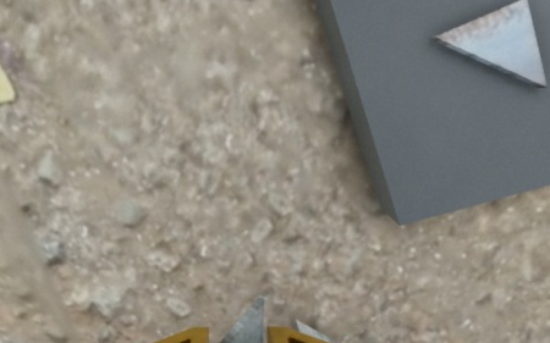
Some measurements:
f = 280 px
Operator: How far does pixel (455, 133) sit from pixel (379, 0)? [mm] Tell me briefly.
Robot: ~56 millimeters
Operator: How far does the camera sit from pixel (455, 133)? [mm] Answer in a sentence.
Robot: Its depth is about 114 millimeters.
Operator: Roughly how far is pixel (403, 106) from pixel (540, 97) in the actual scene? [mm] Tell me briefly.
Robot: roughly 49 millimeters
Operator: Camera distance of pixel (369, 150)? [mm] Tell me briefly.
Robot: 117 millimeters or so.
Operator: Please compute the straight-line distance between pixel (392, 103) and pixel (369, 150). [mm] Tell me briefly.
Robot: Around 20 millimeters.
